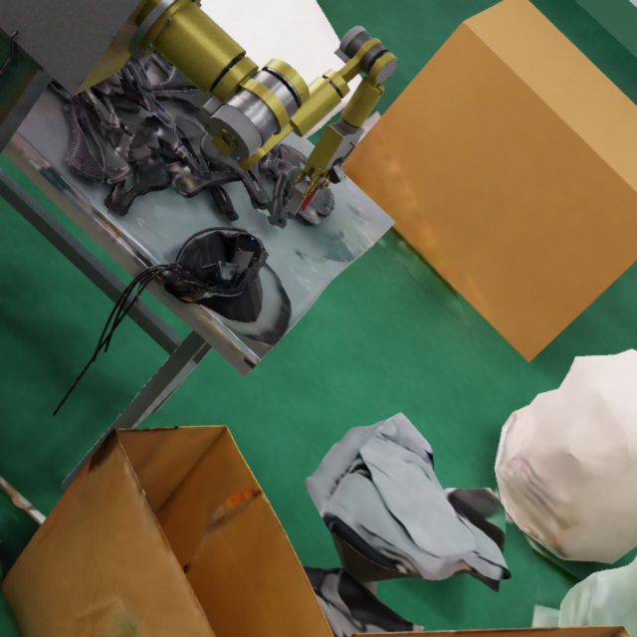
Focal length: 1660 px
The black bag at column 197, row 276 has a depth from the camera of 3.35 m.
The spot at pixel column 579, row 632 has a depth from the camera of 3.86 m.
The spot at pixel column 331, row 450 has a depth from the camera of 3.85 m.
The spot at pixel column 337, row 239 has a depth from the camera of 3.82 m.
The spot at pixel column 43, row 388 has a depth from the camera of 4.08 m.
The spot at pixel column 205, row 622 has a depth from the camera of 3.11 m.
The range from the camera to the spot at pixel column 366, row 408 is 4.84 m.
